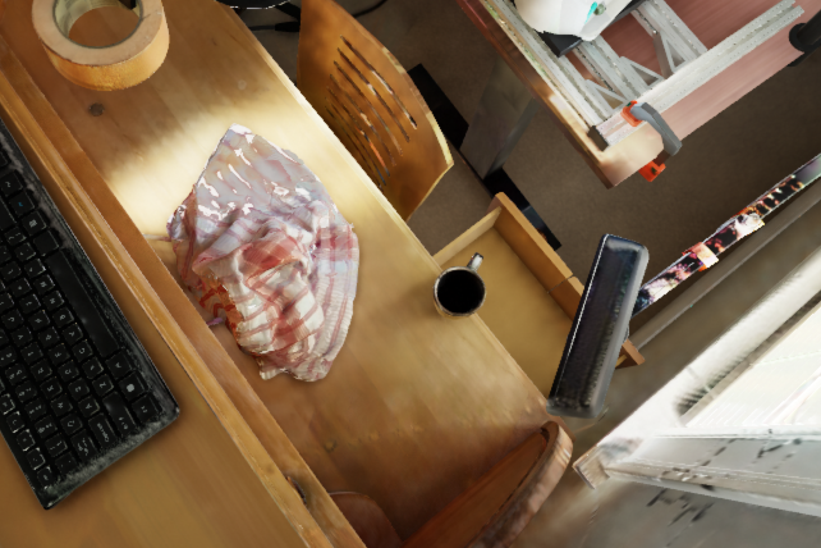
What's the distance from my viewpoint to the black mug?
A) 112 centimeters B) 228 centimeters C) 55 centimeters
A
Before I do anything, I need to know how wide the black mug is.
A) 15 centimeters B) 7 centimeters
B
